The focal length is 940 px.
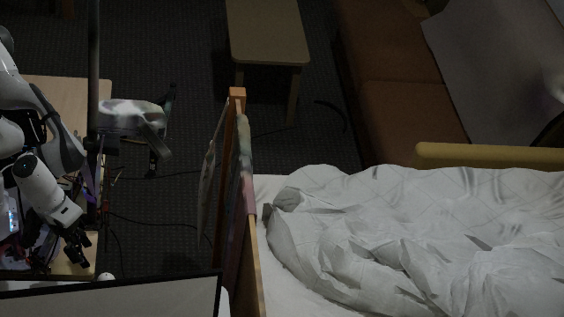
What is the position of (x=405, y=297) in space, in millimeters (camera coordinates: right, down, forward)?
(399, 447, 3034)

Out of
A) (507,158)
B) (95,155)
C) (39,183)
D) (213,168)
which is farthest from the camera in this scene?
(507,158)

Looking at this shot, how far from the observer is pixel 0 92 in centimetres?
244.0

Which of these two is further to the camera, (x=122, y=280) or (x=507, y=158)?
(x=507, y=158)

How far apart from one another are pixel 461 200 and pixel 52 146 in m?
1.678

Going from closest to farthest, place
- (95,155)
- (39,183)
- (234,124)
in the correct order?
(39,183) < (95,155) < (234,124)

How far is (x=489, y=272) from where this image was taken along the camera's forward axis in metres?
2.921

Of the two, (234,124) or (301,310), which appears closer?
(301,310)

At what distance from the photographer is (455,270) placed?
3.101 metres

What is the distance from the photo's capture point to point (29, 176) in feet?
7.668

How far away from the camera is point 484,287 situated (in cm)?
286.2

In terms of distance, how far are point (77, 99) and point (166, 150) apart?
1113 mm

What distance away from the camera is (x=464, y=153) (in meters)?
3.803

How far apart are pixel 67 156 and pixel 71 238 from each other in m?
0.221

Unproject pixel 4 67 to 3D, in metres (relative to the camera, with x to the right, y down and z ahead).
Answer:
(-0.723, -0.238, 2.456)

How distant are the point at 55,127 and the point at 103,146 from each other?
48.0cm

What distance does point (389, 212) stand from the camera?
135.57 inches

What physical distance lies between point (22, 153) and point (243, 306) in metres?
0.852

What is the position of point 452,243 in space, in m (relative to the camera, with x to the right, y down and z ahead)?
(0.600, 0.299, 3.313)

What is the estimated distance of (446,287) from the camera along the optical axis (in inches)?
118.74

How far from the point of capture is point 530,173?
3.714m

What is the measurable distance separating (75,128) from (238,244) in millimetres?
911

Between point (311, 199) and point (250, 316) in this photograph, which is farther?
point (311, 199)
